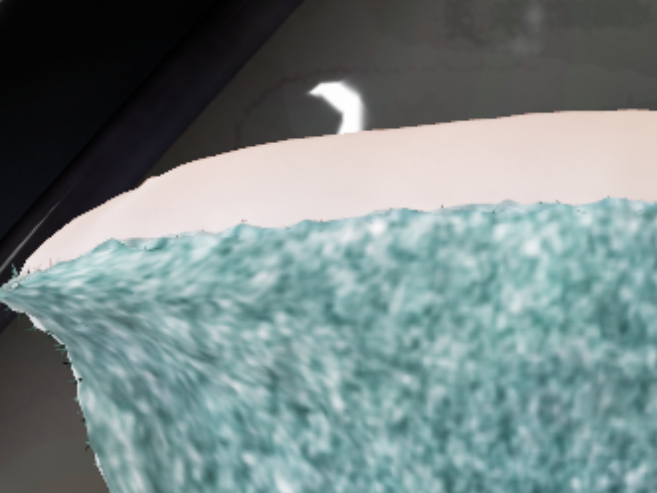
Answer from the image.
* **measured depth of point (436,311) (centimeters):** 6.0
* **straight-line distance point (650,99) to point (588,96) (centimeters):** 0.7
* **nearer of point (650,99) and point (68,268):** point (68,268)
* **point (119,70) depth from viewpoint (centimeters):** 13.8
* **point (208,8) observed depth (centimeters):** 14.2
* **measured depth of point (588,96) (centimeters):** 13.8
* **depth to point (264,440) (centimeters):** 6.7
